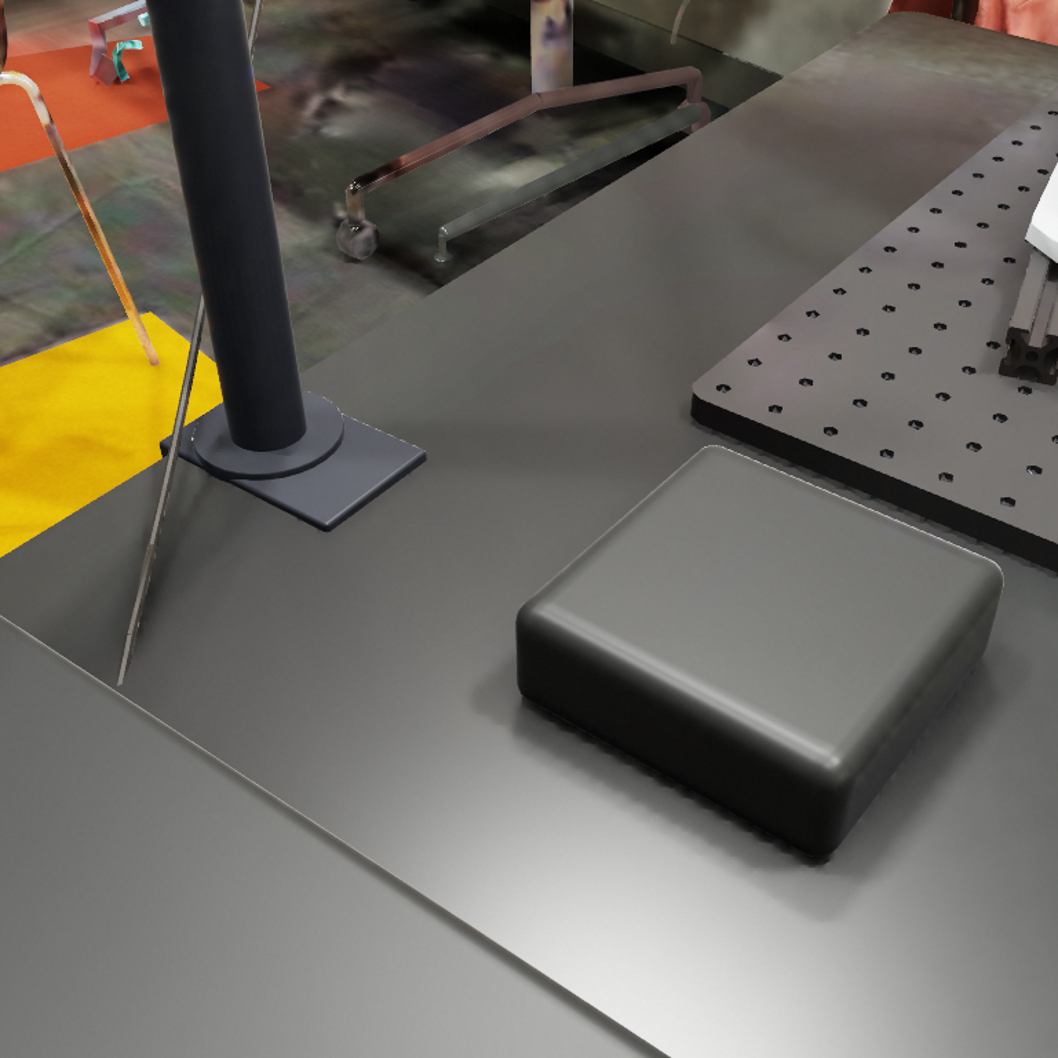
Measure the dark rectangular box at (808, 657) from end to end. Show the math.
Real size: about 12.2 cm
Endpoints: (596, 540), (929, 724)
Apparent size = sqrt((929 - 596)^2 + (724 - 540)^2) = 380 px
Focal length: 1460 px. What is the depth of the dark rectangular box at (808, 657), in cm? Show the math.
Distance = focal length * real size / apparent size = 1460 * 12.2 / 380 = 46.9 cm
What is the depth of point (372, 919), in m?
0.32
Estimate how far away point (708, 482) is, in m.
0.51
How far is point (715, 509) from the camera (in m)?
0.50
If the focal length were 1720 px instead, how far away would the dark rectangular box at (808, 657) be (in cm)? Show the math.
Distance = focal length * real size / apparent size = 1720 * 12.2 / 380 = 55.2 cm
